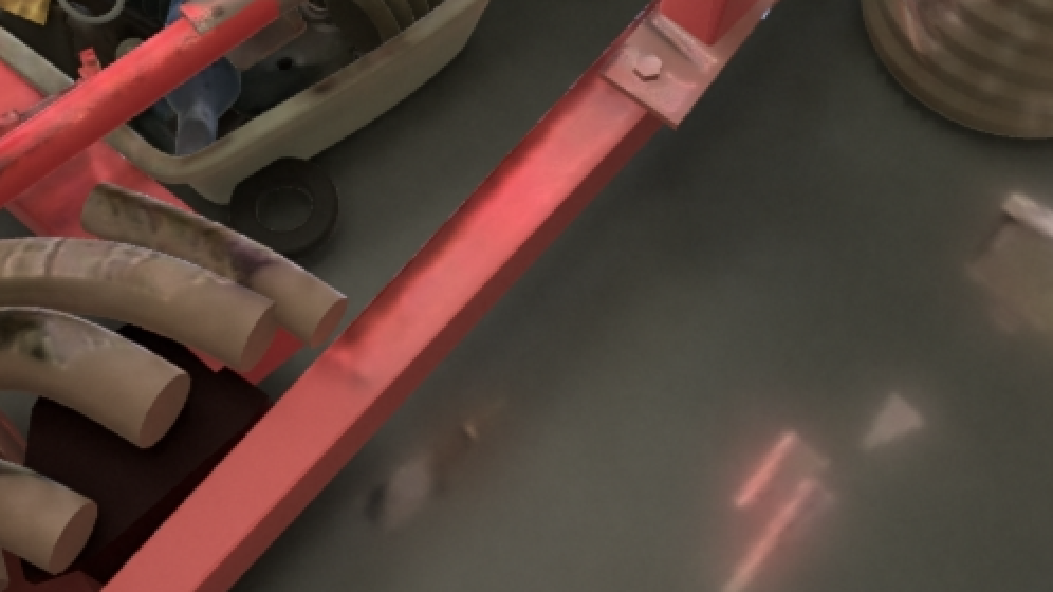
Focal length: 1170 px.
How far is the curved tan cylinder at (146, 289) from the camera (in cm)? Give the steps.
True span ≈ 14.5 cm
Endpoints: (110, 428), (169, 203)
Span in pixels = √((169 − 110)² + (428 − 203)²) = 233 px
Distance from the camera = focal length × true span ÷ span in pixels = 1170 × 14.5 ÷ 233 = 72.8 cm
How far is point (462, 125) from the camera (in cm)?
103.3
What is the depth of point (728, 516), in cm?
86.4
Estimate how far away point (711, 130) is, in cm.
102.9
